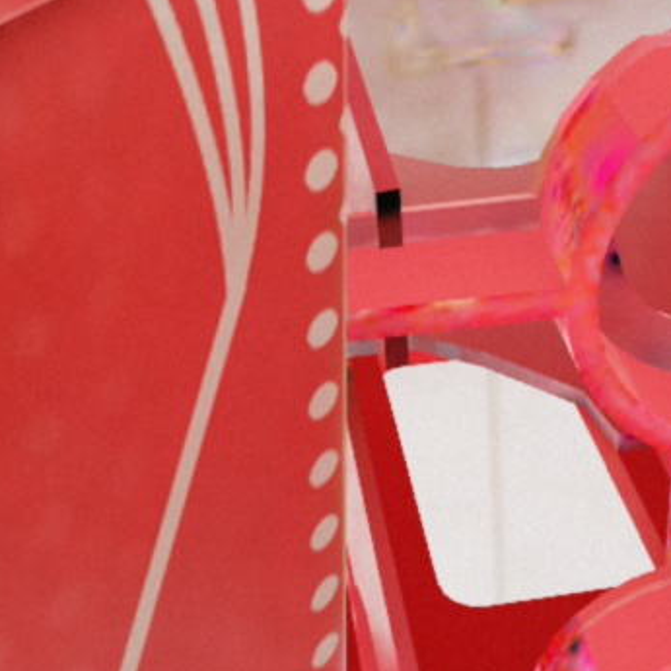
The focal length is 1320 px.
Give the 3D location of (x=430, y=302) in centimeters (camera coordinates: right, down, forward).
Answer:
(0.8, -0.3, 11.8)

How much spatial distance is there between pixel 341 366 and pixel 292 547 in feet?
0.046

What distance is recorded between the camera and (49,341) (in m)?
0.072

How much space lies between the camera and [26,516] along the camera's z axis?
0.241ft

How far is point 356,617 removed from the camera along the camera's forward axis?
0.224 metres

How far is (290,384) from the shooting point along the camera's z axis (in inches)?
3.67

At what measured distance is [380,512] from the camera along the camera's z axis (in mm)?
184

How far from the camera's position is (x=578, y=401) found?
0.533 feet

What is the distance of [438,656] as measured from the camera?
0.739 ft

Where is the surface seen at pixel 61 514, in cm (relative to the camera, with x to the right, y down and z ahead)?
(-1.6, 1.0, 7.6)

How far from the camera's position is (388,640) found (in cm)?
17.3

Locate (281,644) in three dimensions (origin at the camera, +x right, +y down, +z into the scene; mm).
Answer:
(-4, 24, 101)

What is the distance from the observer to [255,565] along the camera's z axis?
9.5 cm

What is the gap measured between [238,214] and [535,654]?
15.9 cm

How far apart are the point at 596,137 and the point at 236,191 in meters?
0.048
